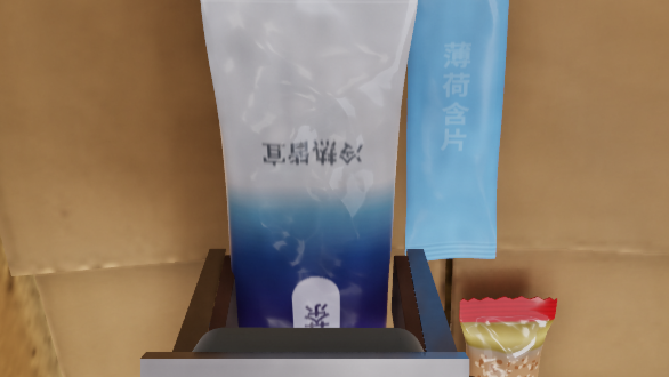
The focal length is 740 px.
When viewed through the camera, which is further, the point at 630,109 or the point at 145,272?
the point at 145,272

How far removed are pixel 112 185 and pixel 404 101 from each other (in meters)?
0.081

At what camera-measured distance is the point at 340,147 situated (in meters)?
0.143

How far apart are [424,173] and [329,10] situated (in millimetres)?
71

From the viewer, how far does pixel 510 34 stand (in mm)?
180

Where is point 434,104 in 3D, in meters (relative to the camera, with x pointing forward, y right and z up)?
(0.186, 0.025, 0.021)

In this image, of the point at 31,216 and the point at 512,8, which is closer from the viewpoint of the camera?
the point at 512,8

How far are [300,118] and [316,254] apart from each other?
0.095ft

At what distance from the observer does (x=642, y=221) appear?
20.3 centimetres

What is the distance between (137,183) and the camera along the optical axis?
0.197m

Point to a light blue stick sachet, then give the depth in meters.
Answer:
(462,97), 0.185 meters

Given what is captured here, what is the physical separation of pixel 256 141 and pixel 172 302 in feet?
0.333

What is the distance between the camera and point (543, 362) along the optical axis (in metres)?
0.238

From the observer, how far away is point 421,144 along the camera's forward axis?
192 millimetres

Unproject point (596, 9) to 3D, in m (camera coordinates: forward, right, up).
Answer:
(0.176, 0.062, 0.043)

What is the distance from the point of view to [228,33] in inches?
5.33

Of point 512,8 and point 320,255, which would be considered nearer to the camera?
point 320,255

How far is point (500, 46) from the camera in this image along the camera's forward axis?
0.587 ft
